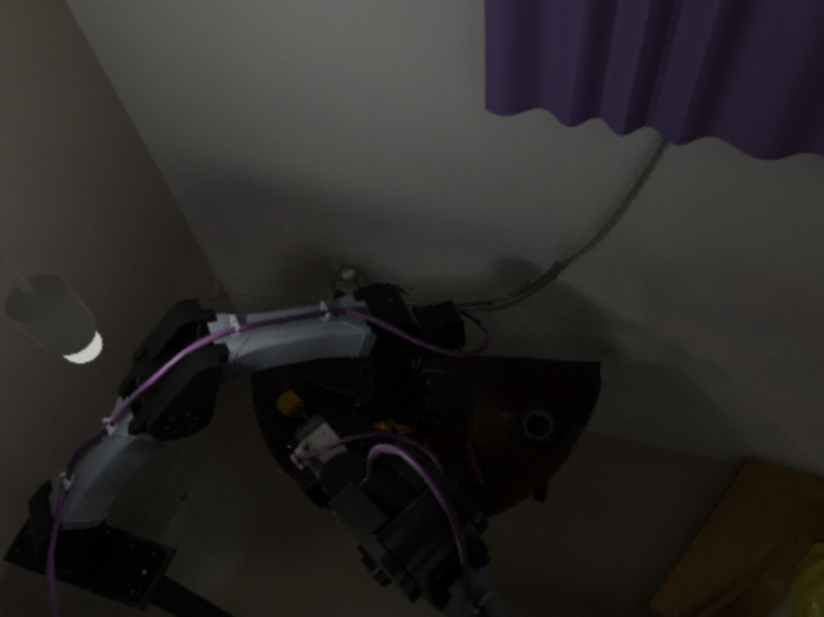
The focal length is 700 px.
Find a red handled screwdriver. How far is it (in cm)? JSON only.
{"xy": [477, 482], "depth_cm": 99.3}
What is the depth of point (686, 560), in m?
1.464
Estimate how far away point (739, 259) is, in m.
1.056
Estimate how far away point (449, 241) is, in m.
1.194
